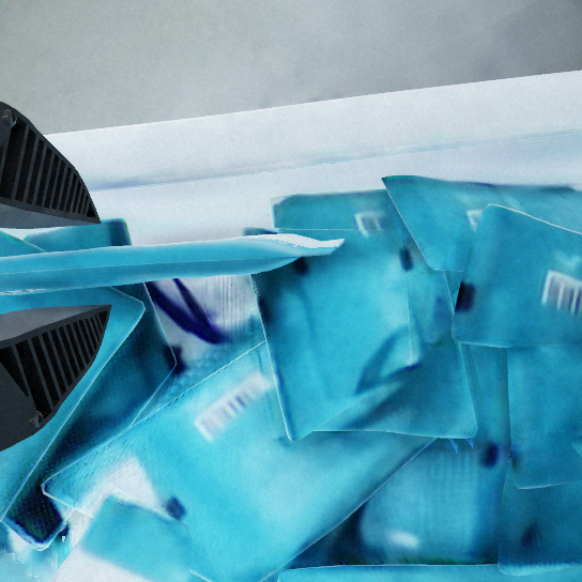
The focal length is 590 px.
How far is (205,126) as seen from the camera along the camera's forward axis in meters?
0.190

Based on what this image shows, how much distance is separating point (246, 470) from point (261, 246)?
0.304 feet

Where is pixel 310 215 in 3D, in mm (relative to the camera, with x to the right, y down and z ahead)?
(8, -29, 228)

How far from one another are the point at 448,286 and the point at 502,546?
8.5 centimetres

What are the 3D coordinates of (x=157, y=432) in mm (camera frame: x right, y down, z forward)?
(-50, 54, 235)

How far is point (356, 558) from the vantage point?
213mm

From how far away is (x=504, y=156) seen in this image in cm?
19.7

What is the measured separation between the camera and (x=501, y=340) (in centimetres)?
18.0

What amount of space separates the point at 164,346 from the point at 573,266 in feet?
0.557

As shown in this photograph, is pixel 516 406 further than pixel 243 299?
No

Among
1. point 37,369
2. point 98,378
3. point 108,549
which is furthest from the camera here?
point 98,378

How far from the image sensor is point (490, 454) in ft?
0.618

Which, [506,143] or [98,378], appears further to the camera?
[98,378]

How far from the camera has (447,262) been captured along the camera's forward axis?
0.639 feet

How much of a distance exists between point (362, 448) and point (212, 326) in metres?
0.099

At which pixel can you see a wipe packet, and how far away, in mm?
(544, 274), 183 mm

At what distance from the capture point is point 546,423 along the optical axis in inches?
6.96

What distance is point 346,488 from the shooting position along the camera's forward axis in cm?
20.2
